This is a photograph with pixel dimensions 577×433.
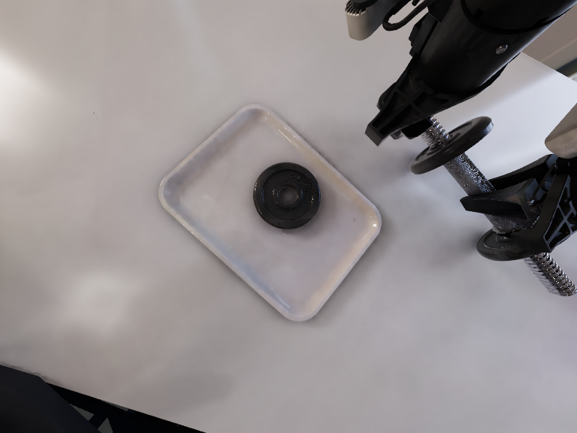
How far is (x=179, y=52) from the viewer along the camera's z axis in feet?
0.861

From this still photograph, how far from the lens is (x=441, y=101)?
153mm

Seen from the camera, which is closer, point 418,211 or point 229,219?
point 229,219

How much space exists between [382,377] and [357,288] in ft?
0.409

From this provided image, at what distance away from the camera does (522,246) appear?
6.77 inches

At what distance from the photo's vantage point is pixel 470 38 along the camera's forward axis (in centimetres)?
10.8

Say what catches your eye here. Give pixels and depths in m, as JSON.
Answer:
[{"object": "black plate", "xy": [289, 179], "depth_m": 0.245}, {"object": "silver dumbbell bar", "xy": [551, 276], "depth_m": 0.235}, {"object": "white tray", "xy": [296, 274], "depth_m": 0.244}]

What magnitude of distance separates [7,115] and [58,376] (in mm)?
325

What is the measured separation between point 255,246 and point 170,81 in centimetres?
26.6

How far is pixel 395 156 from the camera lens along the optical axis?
0.288 m

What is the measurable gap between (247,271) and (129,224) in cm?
16.3

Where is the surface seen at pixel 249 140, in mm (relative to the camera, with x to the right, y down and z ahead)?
(-57, -109, 257)

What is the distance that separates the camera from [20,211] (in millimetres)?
216

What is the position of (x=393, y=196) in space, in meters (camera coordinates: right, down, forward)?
(0.164, -0.031, 0.280)

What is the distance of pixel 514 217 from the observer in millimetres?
207

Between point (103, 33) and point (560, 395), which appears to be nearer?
point (103, 33)

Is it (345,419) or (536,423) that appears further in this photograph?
(536,423)

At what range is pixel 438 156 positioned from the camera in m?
0.219
